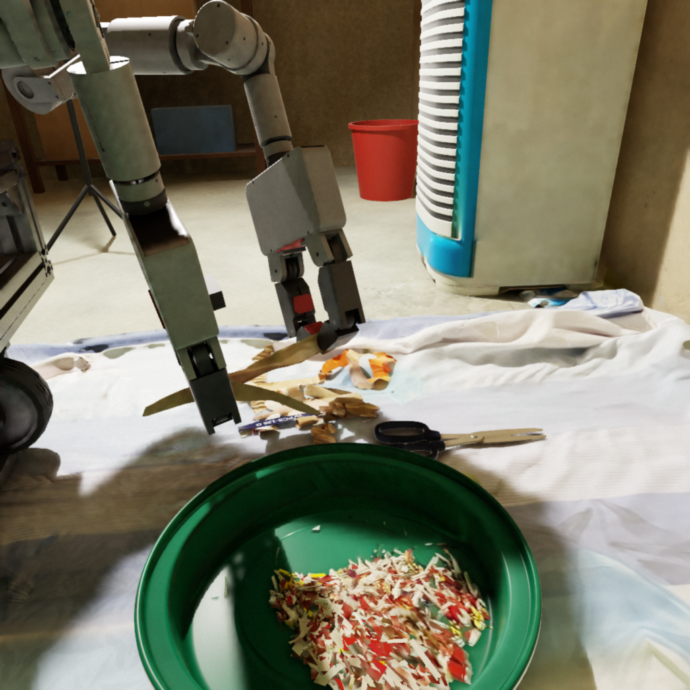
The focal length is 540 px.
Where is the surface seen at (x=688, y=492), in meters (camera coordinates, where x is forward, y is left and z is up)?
(0.660, -0.420, -0.180)

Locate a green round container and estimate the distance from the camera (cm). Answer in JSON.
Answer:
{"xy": [250, 499], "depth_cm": 63.0}

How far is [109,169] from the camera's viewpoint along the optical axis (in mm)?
466

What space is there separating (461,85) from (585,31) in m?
0.240

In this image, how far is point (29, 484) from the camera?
0.710 metres

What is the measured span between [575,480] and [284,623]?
15.75 inches

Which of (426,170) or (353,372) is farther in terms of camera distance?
(426,170)

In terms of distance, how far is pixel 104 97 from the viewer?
0.424 m

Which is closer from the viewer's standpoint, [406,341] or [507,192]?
[406,341]

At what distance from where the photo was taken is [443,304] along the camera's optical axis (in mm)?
1213

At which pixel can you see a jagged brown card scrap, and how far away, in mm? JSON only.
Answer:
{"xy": [300, 349], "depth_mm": 778}

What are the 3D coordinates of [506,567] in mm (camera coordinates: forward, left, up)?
(511, -152, -210)

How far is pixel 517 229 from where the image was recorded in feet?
3.872

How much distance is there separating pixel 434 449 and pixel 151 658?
0.419 metres

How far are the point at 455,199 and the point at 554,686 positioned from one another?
930mm

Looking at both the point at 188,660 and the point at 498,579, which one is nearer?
the point at 188,660

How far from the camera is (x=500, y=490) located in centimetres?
67.3

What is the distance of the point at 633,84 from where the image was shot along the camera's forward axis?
1112 millimetres

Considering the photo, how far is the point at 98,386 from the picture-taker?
36.65 inches
